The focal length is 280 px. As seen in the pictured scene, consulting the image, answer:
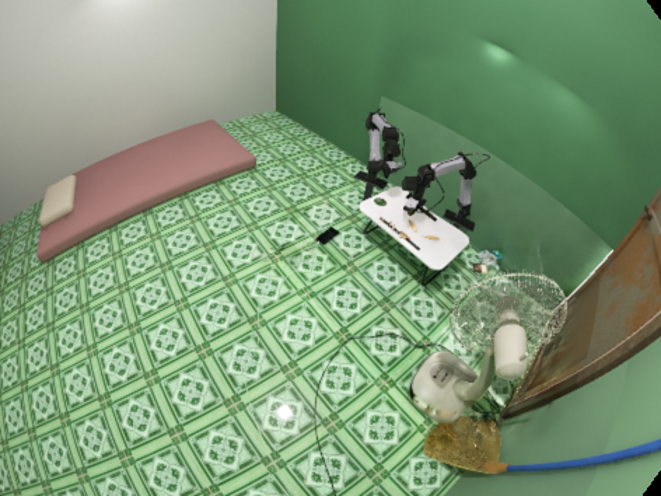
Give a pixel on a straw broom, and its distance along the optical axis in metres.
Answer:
(481, 453), 0.792 metres

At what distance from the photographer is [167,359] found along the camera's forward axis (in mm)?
1101

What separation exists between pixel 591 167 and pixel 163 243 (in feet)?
8.23

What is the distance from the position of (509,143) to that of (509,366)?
1246 millimetres

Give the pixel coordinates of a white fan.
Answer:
(447, 393)

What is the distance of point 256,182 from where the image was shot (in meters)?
2.06

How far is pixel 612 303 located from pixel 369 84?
210.0 centimetres

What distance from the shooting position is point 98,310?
1185 mm

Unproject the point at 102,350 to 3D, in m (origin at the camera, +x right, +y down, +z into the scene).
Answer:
(-1.167, 0.538, 1.043)

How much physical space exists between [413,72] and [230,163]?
1509 millimetres

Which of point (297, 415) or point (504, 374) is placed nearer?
point (504, 374)

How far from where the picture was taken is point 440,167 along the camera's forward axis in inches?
49.45

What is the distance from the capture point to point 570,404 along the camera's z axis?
24.54 inches

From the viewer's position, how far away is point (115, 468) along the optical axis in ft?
2.25

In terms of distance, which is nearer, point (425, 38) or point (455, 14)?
point (455, 14)

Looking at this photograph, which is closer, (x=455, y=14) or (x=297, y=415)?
(x=297, y=415)

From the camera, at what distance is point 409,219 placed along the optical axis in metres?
1.54

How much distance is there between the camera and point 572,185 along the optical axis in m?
1.09

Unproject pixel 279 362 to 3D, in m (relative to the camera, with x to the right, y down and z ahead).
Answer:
(-0.228, 0.516, 1.183)
